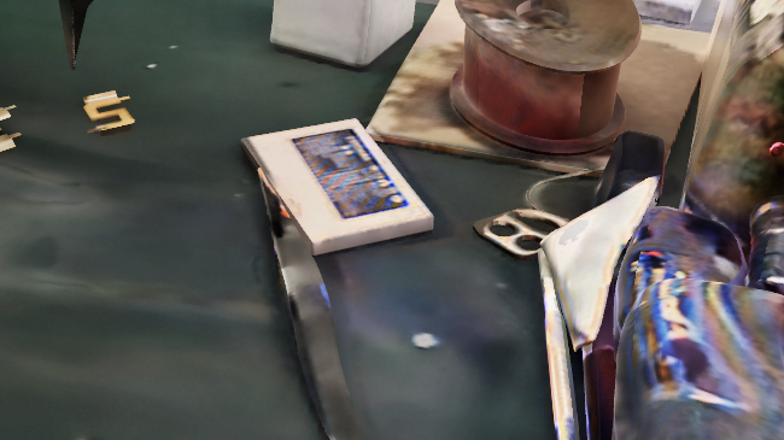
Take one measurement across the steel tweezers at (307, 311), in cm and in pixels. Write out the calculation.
Actual span ≈ 1.5 cm
Edges: (286, 317), (330, 305)
Apparent span = √((330 - 286)² + (317 - 305)²) = 46 px
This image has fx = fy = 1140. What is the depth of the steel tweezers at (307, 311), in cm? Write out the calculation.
Distance = focal length · actual span / apparent span = 1140 · 1.5 / 46 = 37.2 cm
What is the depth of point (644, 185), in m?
0.372
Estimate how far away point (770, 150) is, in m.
0.354
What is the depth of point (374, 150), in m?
0.434
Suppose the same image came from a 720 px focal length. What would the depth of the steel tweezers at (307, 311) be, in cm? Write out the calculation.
Distance = focal length · actual span / apparent span = 720 · 1.5 / 46 = 23.5 cm
